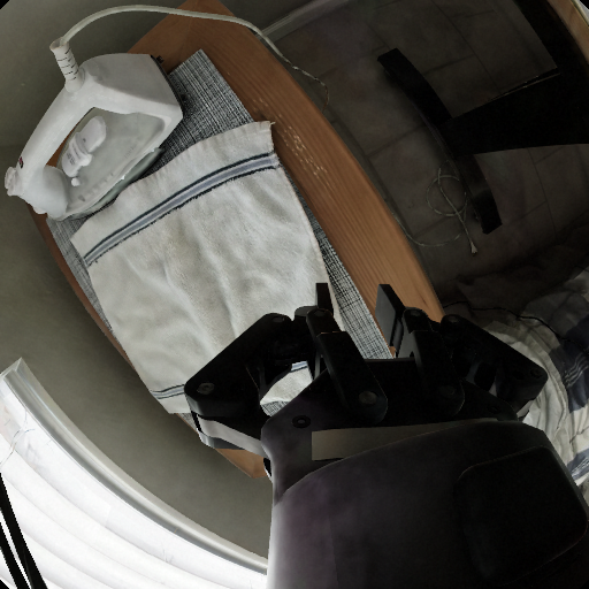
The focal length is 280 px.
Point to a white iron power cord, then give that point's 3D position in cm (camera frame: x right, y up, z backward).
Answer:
(178, 12), at (-8.1, 19.7, -11.4)

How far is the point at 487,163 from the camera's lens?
2.399 feet

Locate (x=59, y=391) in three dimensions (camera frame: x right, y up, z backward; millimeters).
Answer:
(-358, -148, -306)

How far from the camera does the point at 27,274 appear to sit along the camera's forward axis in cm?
32.8

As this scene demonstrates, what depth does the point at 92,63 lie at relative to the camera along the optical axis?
124 mm

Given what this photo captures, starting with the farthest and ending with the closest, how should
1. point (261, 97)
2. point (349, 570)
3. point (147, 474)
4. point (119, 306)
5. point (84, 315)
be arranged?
point (84, 315) → point (147, 474) → point (119, 306) → point (261, 97) → point (349, 570)

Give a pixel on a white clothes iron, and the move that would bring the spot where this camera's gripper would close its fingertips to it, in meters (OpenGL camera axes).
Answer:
[137,97], offset (-0.162, 0.162, 0.006)

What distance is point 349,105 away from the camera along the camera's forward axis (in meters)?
0.729

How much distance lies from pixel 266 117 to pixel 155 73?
122 millimetres

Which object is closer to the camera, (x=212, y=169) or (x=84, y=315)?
(x=212, y=169)

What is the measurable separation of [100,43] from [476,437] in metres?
0.764

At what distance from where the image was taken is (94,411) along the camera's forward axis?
13.65 inches

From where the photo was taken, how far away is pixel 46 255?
38.0 cm

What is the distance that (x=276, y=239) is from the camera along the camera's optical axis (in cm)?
28.0

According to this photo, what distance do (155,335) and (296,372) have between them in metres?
0.189

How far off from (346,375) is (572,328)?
716mm

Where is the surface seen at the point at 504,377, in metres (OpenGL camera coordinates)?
(0.076, -0.030, -0.080)

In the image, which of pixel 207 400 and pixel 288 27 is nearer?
pixel 207 400

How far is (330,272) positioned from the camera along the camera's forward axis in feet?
0.948
